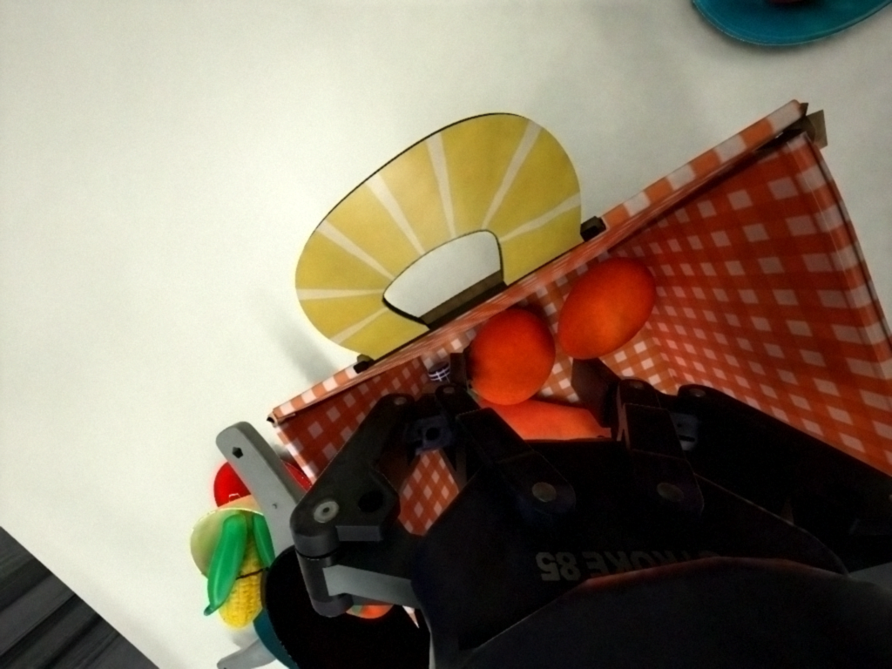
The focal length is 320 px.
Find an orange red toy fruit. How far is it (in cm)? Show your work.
Location: (520, 359)
Opposite edges: (480, 395), (541, 320)
Size in pixels = sqrt((541 - 480)^2 + (395 - 320)^2) = 97 px
Actual size: about 4.8 cm
Distance = focal length * actual size / size in pixels = 320 * 4.8 / 97 = 15.8 cm
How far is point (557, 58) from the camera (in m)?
0.153
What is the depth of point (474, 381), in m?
0.161
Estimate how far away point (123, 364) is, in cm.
25.6
